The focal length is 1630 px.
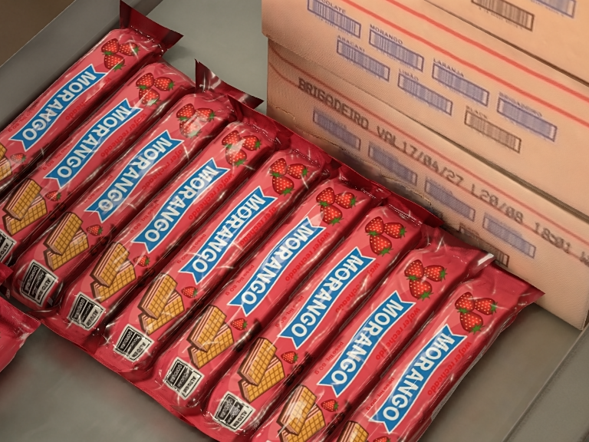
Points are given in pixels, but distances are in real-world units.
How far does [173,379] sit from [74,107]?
0.787 ft

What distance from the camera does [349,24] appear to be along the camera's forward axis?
1.067 m

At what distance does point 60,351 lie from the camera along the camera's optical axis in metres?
1.115

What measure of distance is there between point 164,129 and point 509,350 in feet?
0.974

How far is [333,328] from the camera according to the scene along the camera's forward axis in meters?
1.101

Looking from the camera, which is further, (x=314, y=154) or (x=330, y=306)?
(x=314, y=154)

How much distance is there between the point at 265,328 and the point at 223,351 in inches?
1.38

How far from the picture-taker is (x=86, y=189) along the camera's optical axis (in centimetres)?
116.9

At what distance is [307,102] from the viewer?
1.163 meters

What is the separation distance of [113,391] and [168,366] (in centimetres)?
4.4

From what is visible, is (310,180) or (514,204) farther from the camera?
(310,180)

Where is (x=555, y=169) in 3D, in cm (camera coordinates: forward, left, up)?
(103.7, -16.5, 3.2)

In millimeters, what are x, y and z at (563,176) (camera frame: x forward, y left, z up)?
(1036, -170, 28)

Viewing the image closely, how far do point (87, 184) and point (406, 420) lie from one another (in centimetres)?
29.0

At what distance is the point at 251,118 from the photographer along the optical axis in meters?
1.207

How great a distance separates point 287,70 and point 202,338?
20.3 centimetres

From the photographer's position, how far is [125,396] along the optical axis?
43.14 inches

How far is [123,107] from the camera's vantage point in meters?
1.204

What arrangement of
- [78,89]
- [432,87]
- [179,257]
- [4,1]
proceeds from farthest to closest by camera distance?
[4,1]
[78,89]
[179,257]
[432,87]

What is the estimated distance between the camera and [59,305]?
1.117m

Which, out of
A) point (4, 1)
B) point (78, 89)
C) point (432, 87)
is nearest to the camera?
point (432, 87)

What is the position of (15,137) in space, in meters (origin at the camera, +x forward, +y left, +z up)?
(1.185, 0.203, 0.060)
